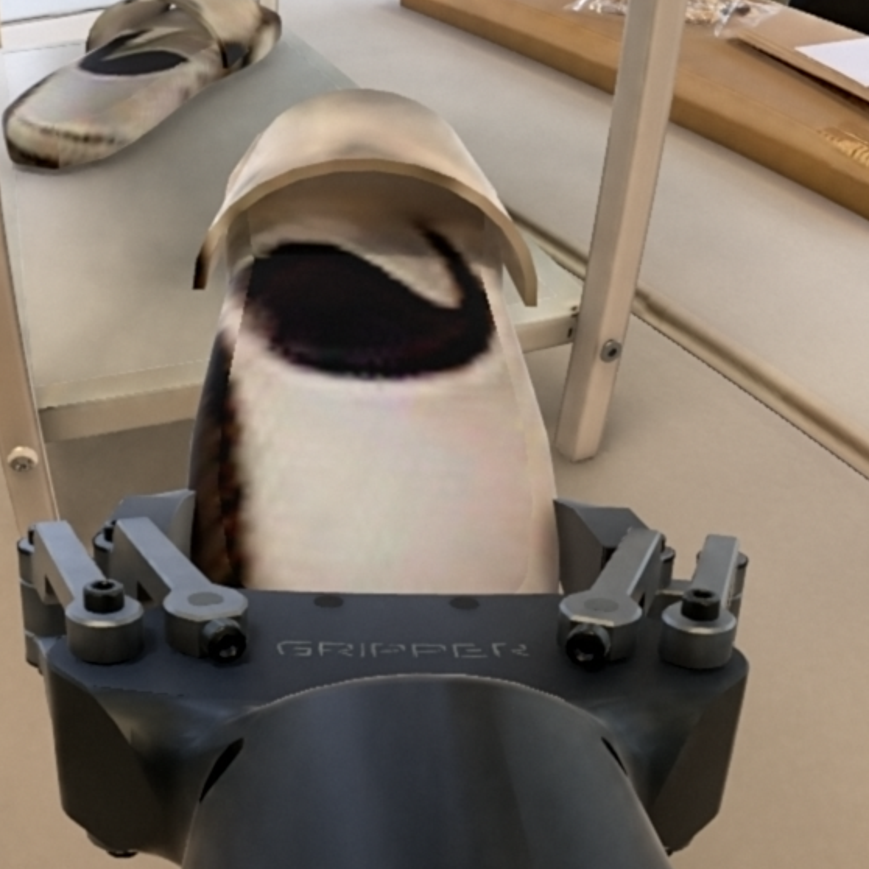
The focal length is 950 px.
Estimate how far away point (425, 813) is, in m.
0.064
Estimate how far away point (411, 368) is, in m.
0.251
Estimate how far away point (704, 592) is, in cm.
11.6
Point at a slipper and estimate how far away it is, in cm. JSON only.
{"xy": [402, 245], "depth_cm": 31.5}
